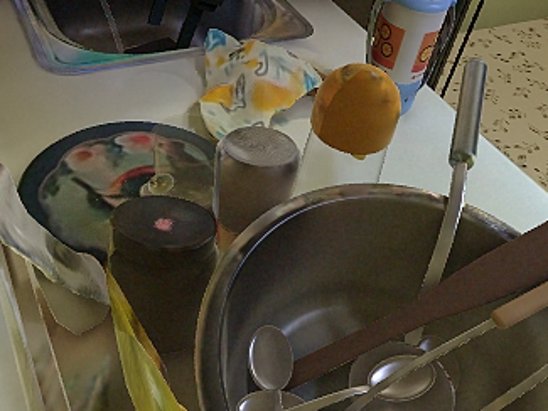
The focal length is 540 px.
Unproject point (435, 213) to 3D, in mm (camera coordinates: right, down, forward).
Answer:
(123, 6, 406)

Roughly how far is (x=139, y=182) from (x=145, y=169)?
0.81 inches

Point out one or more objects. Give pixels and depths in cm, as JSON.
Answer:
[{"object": "yellow packet", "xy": [140, 386], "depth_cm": 23.9}, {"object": "ladle", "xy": [472, 106], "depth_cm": 45.0}]

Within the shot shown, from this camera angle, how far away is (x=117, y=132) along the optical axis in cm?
57.8

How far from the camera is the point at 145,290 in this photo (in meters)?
0.35

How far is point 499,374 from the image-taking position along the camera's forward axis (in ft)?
1.36

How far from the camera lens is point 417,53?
603 millimetres

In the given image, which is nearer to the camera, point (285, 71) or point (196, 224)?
point (196, 224)

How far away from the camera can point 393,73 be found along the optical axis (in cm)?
62.3

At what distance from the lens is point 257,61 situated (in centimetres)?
65.3

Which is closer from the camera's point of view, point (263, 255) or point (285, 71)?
point (263, 255)

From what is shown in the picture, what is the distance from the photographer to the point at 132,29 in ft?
3.35

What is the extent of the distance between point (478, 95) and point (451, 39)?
100.5 cm

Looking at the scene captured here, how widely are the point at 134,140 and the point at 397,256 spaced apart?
30.4 cm

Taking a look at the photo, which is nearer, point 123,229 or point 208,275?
point 123,229

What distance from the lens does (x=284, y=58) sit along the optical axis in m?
0.65

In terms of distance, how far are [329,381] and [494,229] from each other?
168 millimetres

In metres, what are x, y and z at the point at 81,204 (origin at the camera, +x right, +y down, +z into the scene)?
(-0.178, -0.001, 0.501)
